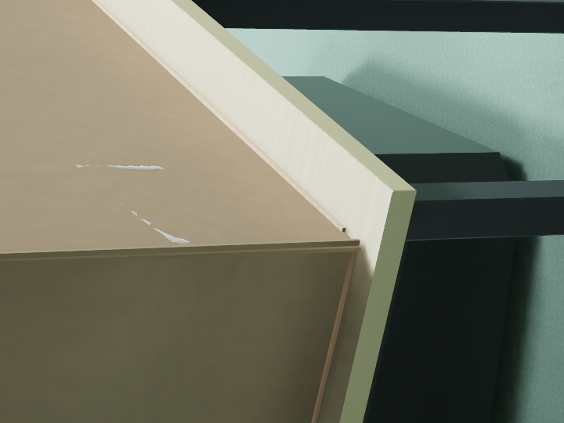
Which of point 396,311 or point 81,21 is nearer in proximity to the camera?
point 81,21

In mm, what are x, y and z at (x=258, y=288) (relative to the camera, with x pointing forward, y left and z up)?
(1947, 21, -67)

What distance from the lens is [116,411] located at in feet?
6.353

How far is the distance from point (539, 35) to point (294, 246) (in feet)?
3.715

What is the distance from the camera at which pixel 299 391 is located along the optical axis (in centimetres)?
202.2

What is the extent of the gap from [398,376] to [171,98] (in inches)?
33.28

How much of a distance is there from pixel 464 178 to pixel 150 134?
0.917 metres

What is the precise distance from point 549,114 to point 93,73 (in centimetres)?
91.2

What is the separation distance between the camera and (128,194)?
1.983m

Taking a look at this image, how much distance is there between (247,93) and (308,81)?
3.990ft

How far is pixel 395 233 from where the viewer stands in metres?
1.954

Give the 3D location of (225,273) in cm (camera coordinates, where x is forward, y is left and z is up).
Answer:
(192.3, 4.9, -5.4)

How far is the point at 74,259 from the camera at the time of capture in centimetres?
184.0

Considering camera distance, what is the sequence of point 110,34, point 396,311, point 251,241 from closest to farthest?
point 251,241 < point 110,34 < point 396,311

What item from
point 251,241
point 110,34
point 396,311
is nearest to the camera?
point 251,241

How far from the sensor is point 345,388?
2009 millimetres

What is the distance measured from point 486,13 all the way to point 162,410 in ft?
2.800

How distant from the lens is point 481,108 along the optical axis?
10.225 feet

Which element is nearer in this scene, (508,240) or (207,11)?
(207,11)

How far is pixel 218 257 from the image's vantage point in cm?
191.2

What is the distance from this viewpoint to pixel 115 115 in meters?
2.153

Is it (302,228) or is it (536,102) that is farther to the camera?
(536,102)

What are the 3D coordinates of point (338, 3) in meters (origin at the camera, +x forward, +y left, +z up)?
(2.523, -0.064, 0.235)
